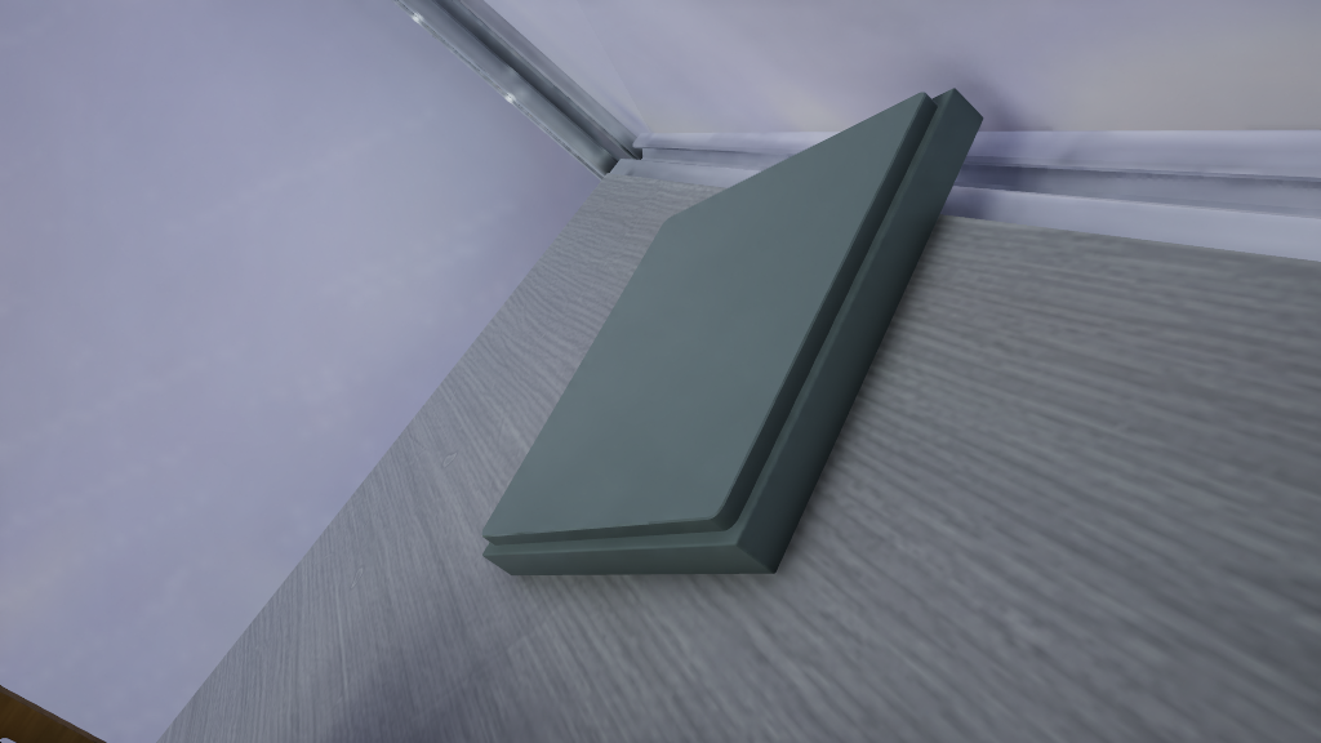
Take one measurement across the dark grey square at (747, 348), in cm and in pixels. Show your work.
Physical size ≈ 13.4 cm
Edge pixels: (615, 575), (890, 107)
Size in the image = √((890 - 615)² + (575 - 107)²) = 543 px
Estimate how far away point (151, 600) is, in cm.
63.7
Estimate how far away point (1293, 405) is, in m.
0.159
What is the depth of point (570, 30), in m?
0.526
